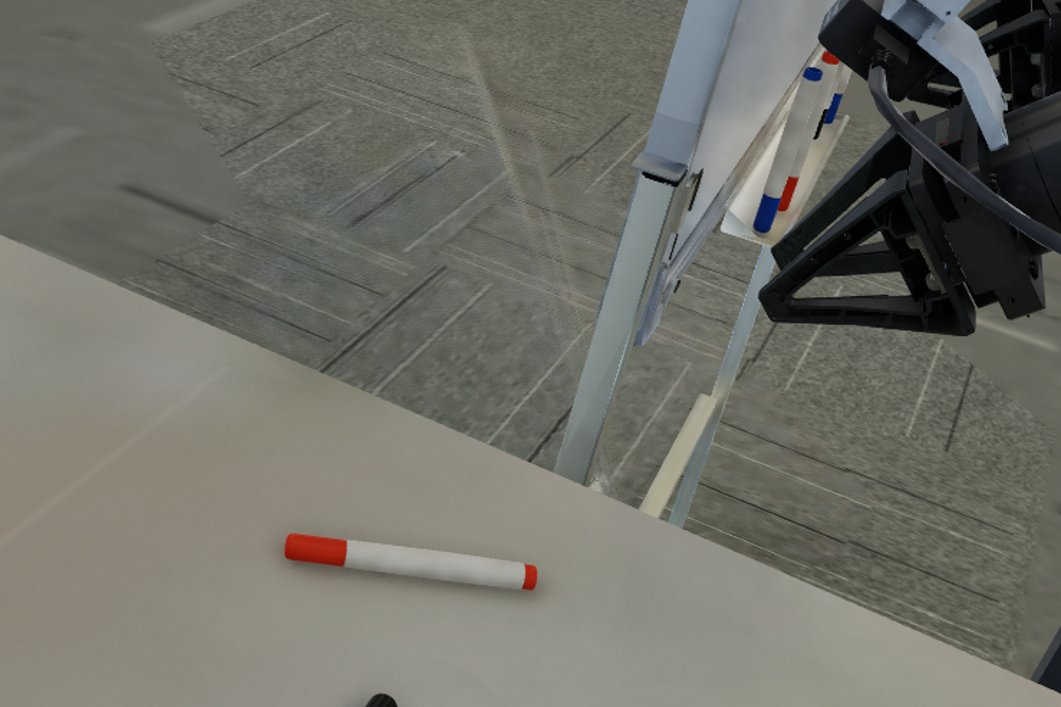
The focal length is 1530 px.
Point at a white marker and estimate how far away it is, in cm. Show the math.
Pixel: (371, 552)
Opposite edges: (346, 553), (536, 577)
Size in pixels = √((536 - 346)² + (577 - 553)²) = 192 px
Physical size ≈ 7.6 cm
Depth = focal length × physical size / size in pixels = 1530 × 7.6 / 192 = 60.6 cm
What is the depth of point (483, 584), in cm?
59.5
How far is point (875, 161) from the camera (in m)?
0.642
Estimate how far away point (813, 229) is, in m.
0.663
